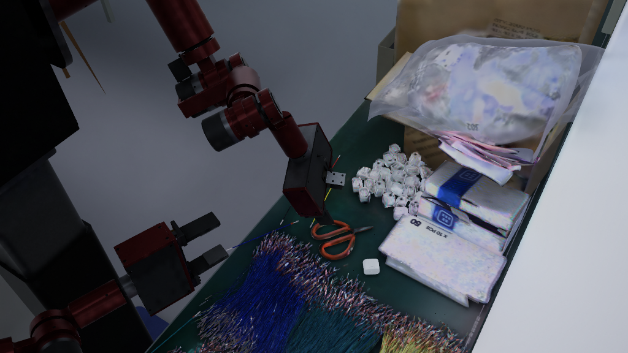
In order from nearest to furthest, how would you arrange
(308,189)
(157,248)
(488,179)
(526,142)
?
(157,248) → (308,189) → (526,142) → (488,179)

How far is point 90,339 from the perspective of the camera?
1240 millimetres

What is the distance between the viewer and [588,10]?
1044 millimetres

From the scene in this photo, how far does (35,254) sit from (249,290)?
0.419 meters

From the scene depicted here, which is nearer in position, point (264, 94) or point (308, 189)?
point (264, 94)

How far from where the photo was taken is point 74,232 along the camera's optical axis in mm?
1084

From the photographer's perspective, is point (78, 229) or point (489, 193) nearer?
point (489, 193)

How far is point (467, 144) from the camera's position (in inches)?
37.52

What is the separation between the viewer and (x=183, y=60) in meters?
1.043

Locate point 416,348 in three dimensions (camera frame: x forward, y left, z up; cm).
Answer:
(89.0, -17.2, -28.7)

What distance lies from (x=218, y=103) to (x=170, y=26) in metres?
0.172

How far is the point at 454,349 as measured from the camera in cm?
89.5

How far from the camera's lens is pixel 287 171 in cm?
92.5

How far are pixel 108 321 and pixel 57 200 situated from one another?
39.5cm

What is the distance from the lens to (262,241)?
41.95 inches

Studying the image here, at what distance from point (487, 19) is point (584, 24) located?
196 millimetres

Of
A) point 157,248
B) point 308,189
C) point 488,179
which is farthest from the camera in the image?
point 488,179

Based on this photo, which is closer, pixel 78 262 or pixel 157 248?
pixel 157 248

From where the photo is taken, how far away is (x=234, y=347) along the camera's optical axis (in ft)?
2.995

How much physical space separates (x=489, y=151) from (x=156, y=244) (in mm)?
609

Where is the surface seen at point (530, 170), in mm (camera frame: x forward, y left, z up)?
(996, -404, 12)

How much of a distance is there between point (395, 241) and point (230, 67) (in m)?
0.470

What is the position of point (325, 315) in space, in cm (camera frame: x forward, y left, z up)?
(94.4, -2.1, -24.7)
